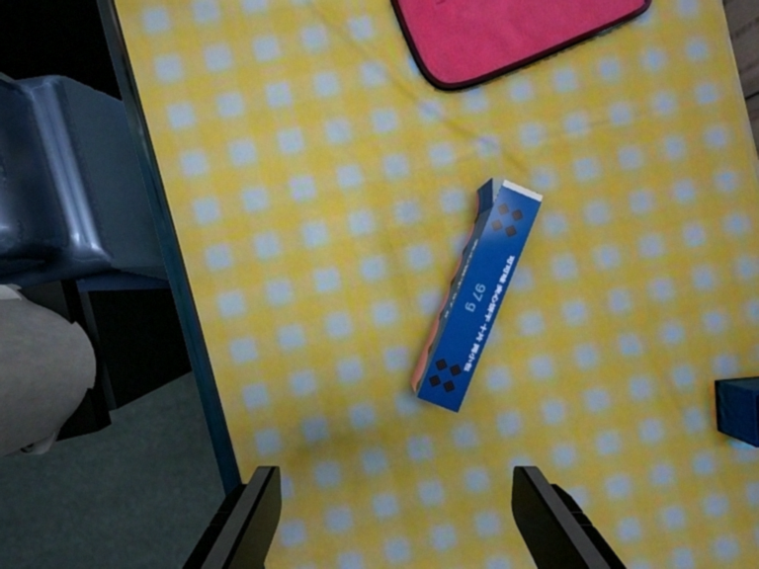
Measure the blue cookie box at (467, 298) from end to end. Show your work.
Physical size ~ 24.3 cm
Opposite edges: (427, 401), (514, 183)
Apparent size = sqrt((514 - 427)**2 + (401 - 183)**2) = 235 px
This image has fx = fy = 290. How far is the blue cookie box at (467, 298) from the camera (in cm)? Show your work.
Depth = focal length * physical size / apparent size = 290 * 24.3 / 235 = 30.0 cm
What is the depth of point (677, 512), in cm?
36.2
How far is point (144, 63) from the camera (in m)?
0.330
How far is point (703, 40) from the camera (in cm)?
35.8
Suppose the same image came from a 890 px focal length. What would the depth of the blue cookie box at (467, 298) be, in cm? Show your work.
Depth = focal length * physical size / apparent size = 890 * 24.3 / 235 = 92.0 cm
